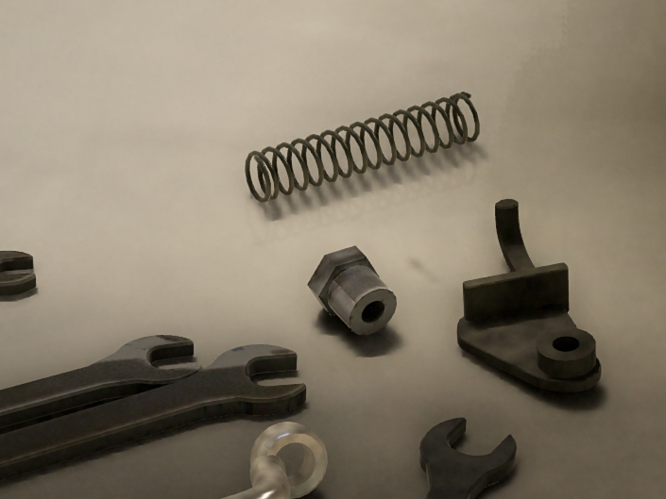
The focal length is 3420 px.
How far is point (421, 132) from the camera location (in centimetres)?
81.2

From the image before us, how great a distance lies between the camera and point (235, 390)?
28.71 inches

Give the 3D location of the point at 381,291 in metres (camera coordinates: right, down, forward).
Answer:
(0.011, 0.009, 0.749)

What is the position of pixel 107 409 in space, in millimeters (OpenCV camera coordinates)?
(-48, 34, 722)

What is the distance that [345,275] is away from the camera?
0.75m

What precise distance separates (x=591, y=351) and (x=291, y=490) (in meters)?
0.08

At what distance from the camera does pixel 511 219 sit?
0.78 meters

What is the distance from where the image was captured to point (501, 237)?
78.0cm

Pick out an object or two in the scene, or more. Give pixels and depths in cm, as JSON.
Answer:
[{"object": "small dark grey spring", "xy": [446, 117], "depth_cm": 81.6}, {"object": "dark metal bracket", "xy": [498, 320], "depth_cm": 75.4}, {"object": "grey hex fitting", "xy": [364, 295], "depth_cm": 74.7}, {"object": "black open-end wrench", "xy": [442, 465], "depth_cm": 70.9}]

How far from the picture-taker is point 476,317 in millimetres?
755

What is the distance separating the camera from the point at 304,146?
2.654 feet

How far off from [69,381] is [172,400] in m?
0.02

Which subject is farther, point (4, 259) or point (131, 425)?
point (4, 259)

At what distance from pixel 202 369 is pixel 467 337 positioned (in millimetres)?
60

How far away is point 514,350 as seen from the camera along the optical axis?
744 mm

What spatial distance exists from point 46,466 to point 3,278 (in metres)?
0.07

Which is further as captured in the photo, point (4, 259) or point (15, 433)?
point (4, 259)

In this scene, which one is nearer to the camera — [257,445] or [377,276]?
[257,445]
